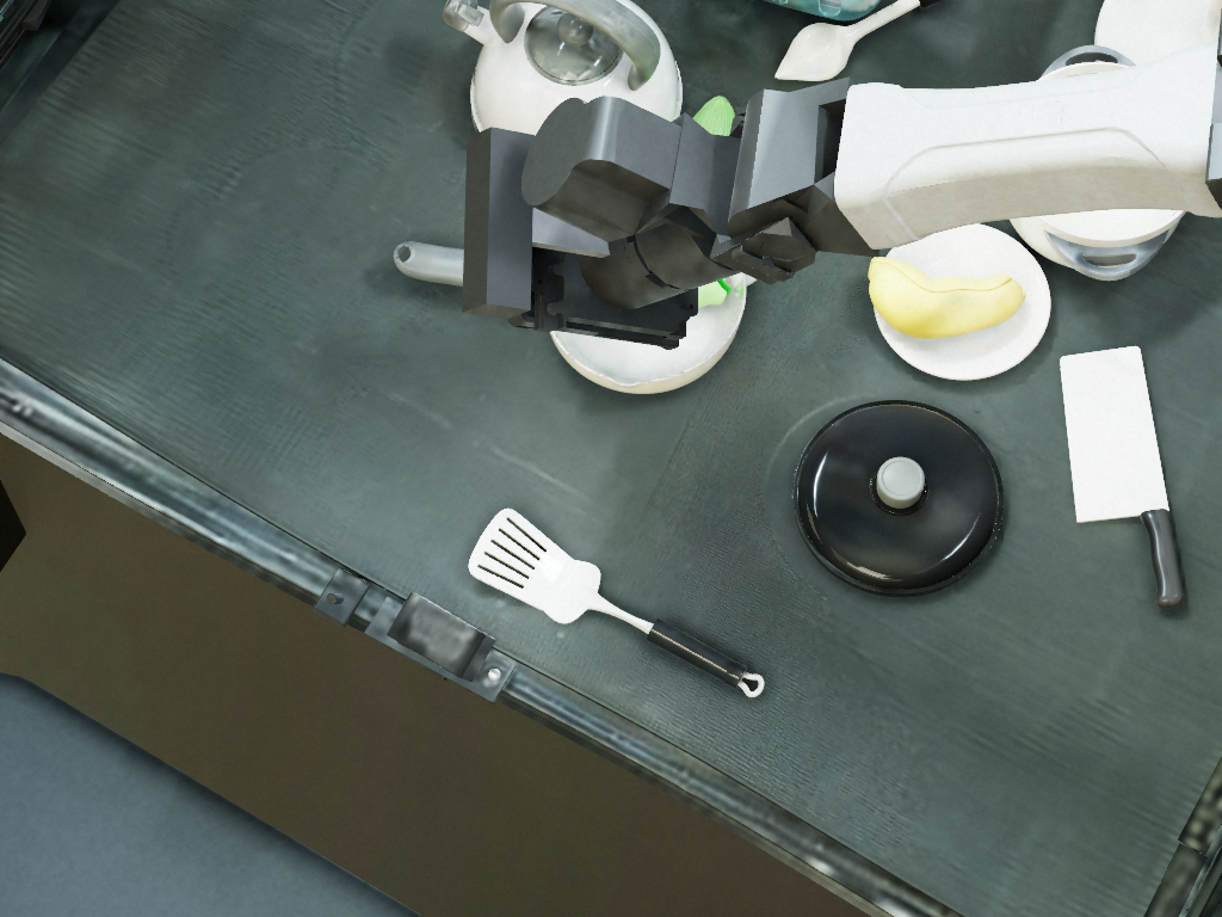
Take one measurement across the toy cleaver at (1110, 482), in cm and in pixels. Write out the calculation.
Physical size ≈ 5.0 cm
Opposite edges: (1074, 489), (1162, 474)
Size in the image = √((1162 - 1074)² + (489 - 474)²) = 89 px
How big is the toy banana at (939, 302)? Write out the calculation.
Physical size ≈ 8.4 cm
Opposite edges: (870, 293), (1015, 313)
Size in the image = √((1015 - 870)² + (313 - 293)²) = 146 px
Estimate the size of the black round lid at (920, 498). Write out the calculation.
Physical size ≈ 11.8 cm
Opposite edges: (792, 498), (1003, 498)
Size in the image = 1003 - 792 = 211 px
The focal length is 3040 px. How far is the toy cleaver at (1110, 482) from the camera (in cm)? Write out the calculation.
Distance = focal length × physical size / size in the image = 3040 × 5.0 / 89 = 170.8 cm
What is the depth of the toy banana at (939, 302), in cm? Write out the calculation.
Distance = focal length × physical size / size in the image = 3040 × 8.4 / 146 = 174.9 cm
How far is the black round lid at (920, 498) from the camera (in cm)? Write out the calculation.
Distance = focal length × physical size / size in the image = 3040 × 11.8 / 211 = 170.0 cm
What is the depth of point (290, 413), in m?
1.729
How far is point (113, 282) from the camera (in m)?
1.763
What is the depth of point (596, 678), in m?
1.665
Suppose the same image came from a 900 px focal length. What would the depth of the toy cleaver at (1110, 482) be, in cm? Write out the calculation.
Distance = focal length × physical size / size in the image = 900 × 5.0 / 89 = 50.6 cm
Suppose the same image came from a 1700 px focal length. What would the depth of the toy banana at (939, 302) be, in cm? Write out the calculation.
Distance = focal length × physical size / size in the image = 1700 × 8.4 / 146 = 97.8 cm
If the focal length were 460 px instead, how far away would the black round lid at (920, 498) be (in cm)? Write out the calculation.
Distance = focal length × physical size / size in the image = 460 × 11.8 / 211 = 25.7 cm
